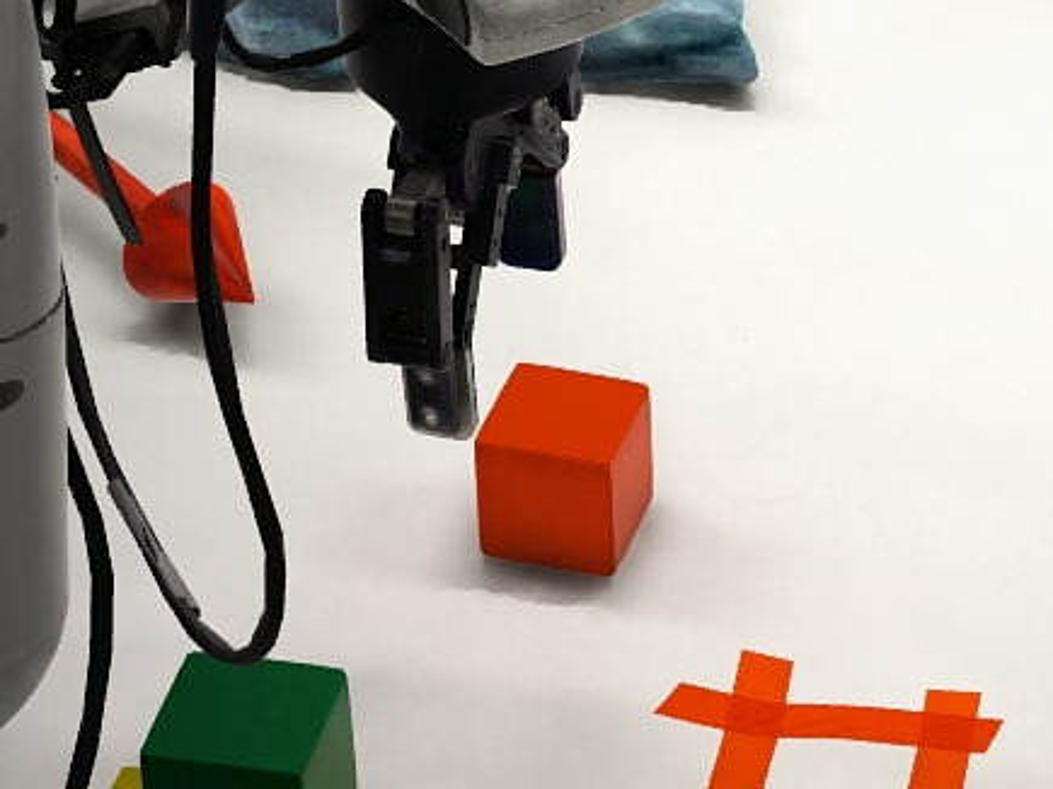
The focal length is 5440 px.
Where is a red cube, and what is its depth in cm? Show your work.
Position in the image: (555, 482)
Edge pixels: (547, 568), (580, 370)
Span in pixels = √((580 − 547)² + (568 − 370)²) = 201 px
Real span ≈ 7.0 cm
Depth = focal length × real span ÷ span in pixels = 5440 × 7.0 ÷ 201 = 189.5 cm
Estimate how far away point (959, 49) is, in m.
2.152
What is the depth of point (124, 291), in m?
2.015
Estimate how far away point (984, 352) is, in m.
1.990
